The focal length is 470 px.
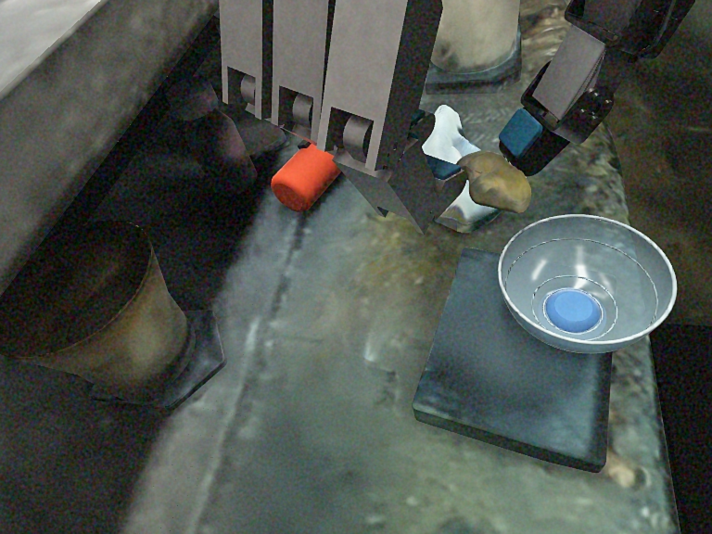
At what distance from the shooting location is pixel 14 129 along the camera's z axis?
15.5 cm

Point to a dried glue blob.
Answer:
(509,185)

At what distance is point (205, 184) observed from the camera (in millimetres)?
439

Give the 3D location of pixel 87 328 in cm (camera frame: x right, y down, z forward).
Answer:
(-16.5, 3.8, 29.1)

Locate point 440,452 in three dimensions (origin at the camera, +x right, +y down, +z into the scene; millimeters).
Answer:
(44, 97, 248)

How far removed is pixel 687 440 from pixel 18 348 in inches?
20.96

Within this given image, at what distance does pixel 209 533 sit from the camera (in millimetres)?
246

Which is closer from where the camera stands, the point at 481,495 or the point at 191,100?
the point at 481,495

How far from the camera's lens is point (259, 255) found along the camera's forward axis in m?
0.366

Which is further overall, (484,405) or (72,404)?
(72,404)

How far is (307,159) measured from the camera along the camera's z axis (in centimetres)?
37.0

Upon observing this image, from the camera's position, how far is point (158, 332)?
272mm

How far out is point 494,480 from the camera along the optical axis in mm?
235

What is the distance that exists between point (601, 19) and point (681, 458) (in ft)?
1.331

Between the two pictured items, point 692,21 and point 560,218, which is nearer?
point 560,218

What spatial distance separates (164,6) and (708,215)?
116.5 centimetres

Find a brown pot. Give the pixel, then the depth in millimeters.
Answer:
[92,305], 303 millimeters

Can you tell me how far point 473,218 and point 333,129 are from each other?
0.186 metres

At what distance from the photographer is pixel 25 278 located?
0.276 m
